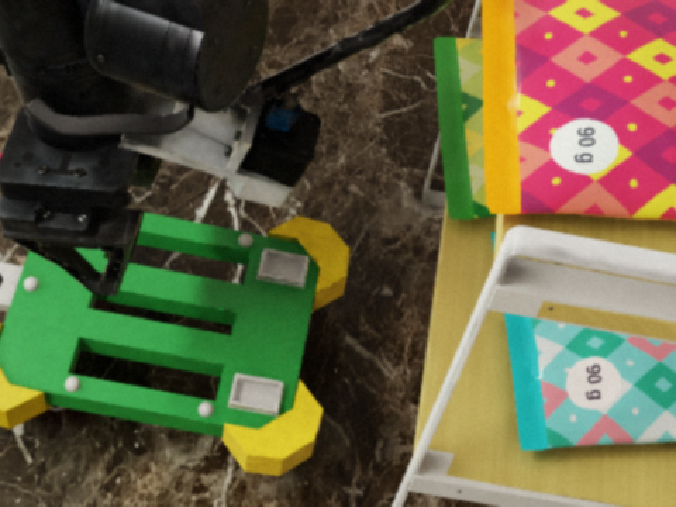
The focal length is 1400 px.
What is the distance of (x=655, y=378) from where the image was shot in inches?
26.88

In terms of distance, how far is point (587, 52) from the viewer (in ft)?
1.863

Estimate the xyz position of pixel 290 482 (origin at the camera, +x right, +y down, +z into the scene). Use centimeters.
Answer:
(-2.8, 13.7, 83.6)

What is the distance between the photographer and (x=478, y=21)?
0.829m

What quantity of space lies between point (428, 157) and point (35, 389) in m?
0.339

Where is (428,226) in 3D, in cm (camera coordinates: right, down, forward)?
(6.2, -1.9, 95.3)

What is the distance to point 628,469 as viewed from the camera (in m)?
0.676

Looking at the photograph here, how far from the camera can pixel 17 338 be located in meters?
0.802

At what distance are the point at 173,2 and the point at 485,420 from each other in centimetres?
25.7

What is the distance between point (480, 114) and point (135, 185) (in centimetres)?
19.9

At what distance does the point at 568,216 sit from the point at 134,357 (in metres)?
0.346

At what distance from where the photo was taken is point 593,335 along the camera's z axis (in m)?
0.695

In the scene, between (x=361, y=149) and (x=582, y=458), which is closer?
(x=582, y=458)

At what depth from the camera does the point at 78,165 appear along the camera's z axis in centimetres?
67.4

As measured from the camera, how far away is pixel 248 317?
82.7 centimetres

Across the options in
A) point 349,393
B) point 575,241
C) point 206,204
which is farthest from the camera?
point 206,204

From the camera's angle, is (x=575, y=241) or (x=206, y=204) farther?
(x=206, y=204)

